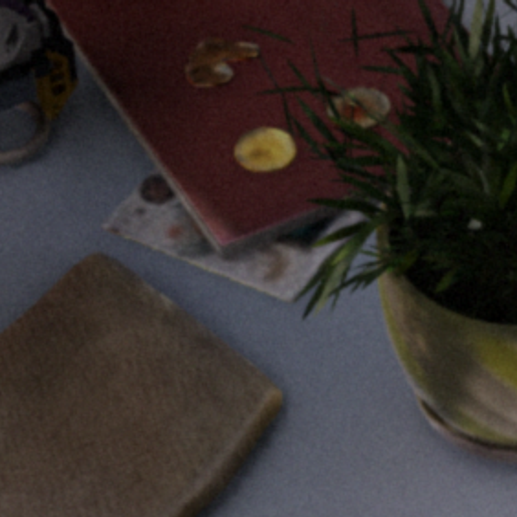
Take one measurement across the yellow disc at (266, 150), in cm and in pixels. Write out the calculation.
True size: about 4.4 cm
Edge pixels: (235, 150), (297, 150)
Apparent size = 297 - 235 = 62 px
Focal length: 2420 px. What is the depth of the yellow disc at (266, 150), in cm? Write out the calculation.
Distance = focal length * true size / apparent size = 2420 * 4.4 / 62 = 171.7 cm
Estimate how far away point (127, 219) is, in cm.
169.7
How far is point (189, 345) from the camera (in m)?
1.600
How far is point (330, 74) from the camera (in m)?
1.781
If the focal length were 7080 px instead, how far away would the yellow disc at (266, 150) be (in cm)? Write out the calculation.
Distance = focal length * true size / apparent size = 7080 * 4.4 / 62 = 502.5 cm
